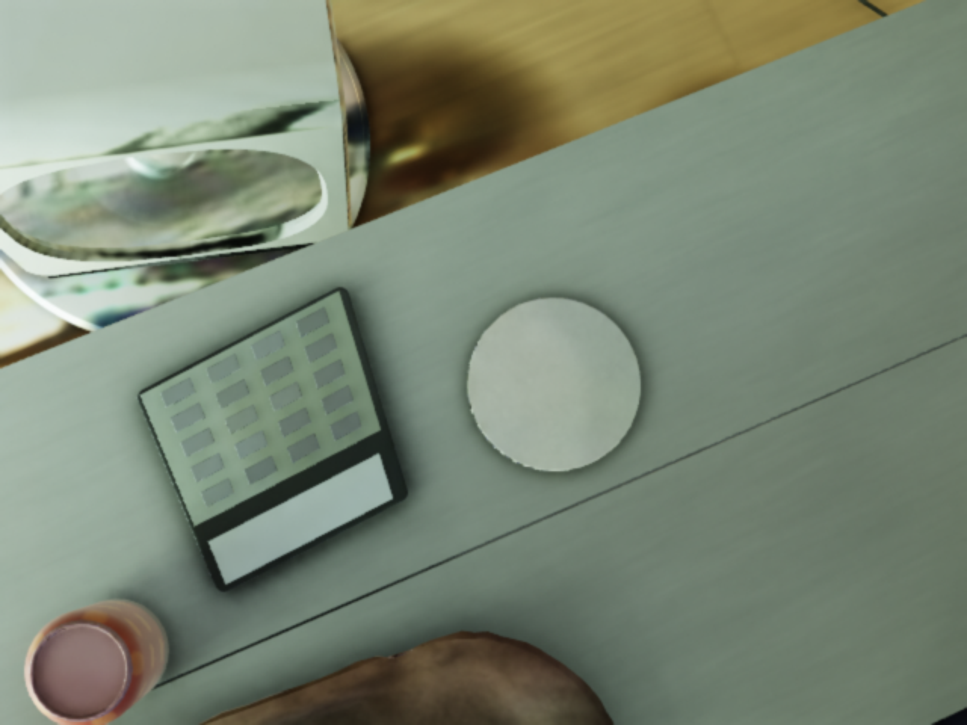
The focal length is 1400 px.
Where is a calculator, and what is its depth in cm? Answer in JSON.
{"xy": [254, 438], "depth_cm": 89.7}
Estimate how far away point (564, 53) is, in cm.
178.1
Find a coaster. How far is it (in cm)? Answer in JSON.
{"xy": [528, 361], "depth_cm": 92.7}
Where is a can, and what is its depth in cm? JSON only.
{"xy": [105, 672], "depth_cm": 77.5}
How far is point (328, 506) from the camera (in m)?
0.898
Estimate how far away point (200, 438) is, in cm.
89.4
